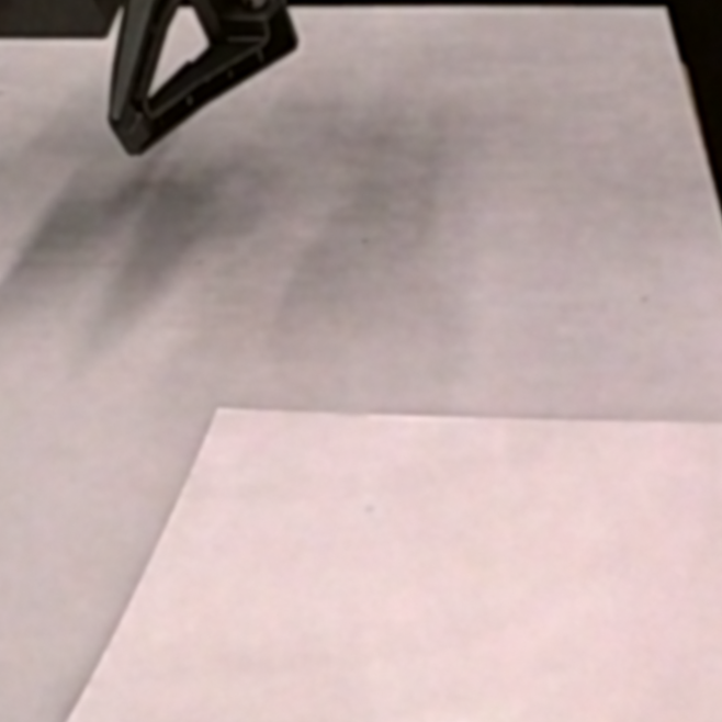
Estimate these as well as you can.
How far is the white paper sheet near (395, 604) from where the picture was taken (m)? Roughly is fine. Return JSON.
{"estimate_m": 0.21}
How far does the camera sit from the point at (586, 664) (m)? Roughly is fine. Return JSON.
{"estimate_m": 0.19}
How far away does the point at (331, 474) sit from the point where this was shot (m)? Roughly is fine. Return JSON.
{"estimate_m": 0.24}
